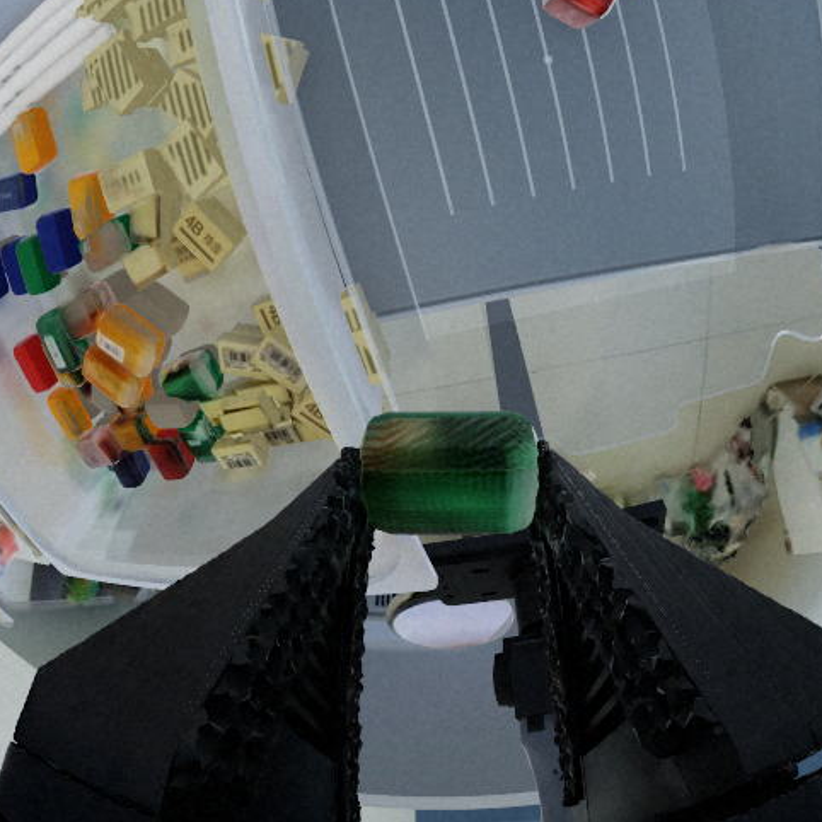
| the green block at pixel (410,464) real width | 3.4 cm. |
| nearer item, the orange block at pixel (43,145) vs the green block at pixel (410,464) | The green block. |
